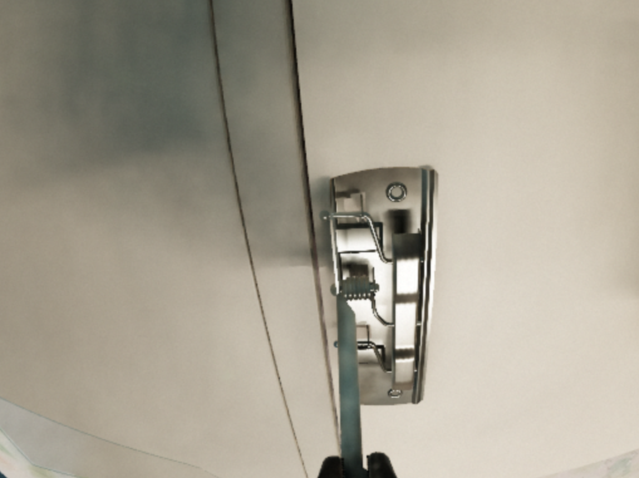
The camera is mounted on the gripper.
Tell me the distance between the camera and point (379, 18).
a) 1.6 inches
b) 0.4 inches
c) 3.4 inches
d) 0.8 inches
c)
What's the depth to point (348, 201)?
a) 4.4 inches
b) 2.7 inches
a)
what is distance of point (619, 290) to the camera
a) 38.2 inches
b) 19.1 inches
c) 9.5 inches
d) 4.7 inches
d)
Please report the distance between the lens and point (299, 90).
a) 4.0 inches
b) 8.5 inches
a)
Point (160, 414) closer than point (348, 329)?
a) No
b) Yes
a)
What's the depth to point (117, 443)?
a) 16.2 inches
b) 7.3 inches
c) 10.8 inches
d) 4.9 inches
b)
